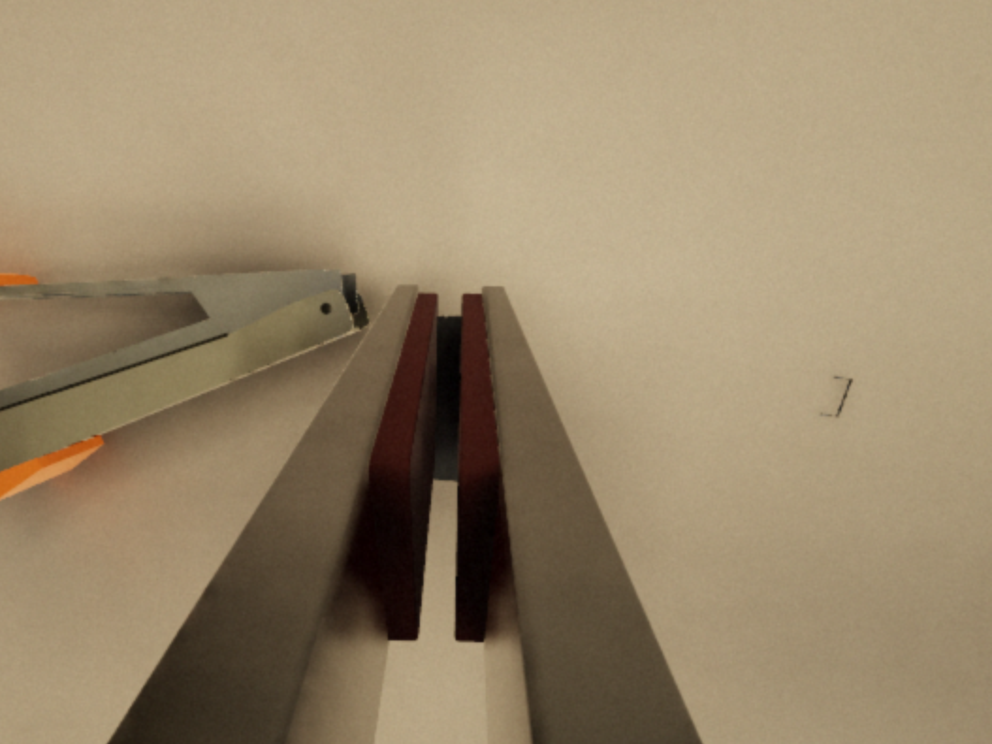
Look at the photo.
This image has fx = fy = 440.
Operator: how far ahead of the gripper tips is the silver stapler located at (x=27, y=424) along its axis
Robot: 0.5 cm.
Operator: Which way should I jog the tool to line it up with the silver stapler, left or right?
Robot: Left.
